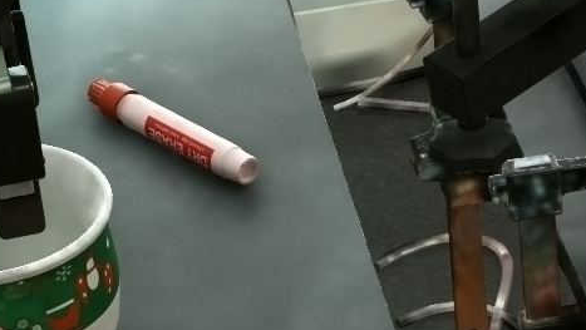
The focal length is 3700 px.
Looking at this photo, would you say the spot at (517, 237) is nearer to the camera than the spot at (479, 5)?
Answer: No.
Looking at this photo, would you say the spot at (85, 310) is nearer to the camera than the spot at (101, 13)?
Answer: Yes.
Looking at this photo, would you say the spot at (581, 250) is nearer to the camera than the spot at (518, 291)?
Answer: Yes.
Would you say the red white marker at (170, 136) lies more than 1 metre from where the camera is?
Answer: Yes.
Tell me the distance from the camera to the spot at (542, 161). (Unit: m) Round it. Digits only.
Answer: 1.8
